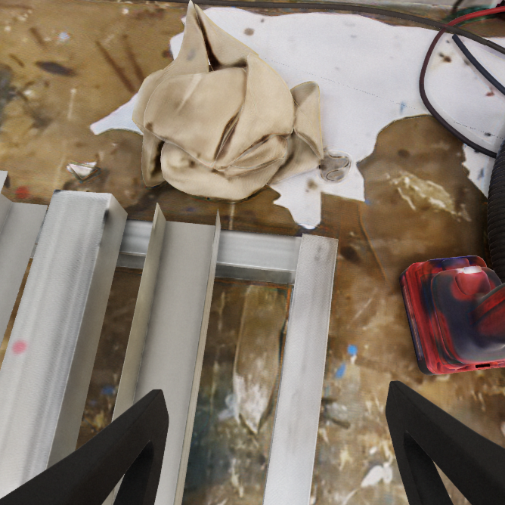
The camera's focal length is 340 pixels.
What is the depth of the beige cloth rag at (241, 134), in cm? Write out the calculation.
Physical size ≈ 18.8 cm
Endpoints: (144, 79), (306, 171)
Size in pixels = sqrt((306 - 144)^2 + (171 - 79)^2) = 186 px
Distance = focal length * physical size / size in pixels = 340 * 18.8 / 186 = 34.4 cm
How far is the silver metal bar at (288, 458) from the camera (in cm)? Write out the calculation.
Physical size ≈ 3.6 cm
Endpoints: (269, 456), (313, 462)
Size in pixels = sqrt((313 - 269)^2 + (462 - 456)^2) = 44 px
Distance = focal length * physical size / size in pixels = 340 * 3.6 / 44 = 27.8 cm
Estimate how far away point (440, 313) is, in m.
0.308
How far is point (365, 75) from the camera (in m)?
0.452
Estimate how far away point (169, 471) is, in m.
0.270
